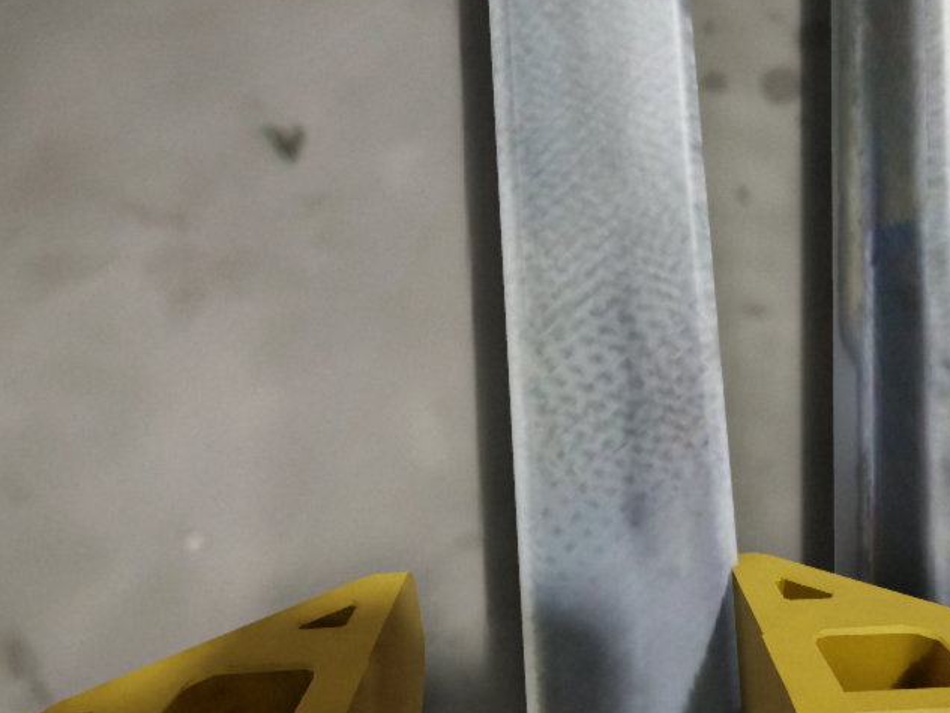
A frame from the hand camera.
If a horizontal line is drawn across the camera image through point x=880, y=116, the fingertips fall below it.
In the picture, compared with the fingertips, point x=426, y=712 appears lower.
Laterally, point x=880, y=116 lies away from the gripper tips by 4cm to the right.
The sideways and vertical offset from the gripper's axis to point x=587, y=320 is 0cm to the right and 3cm up.
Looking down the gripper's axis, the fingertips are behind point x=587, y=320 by 1cm.
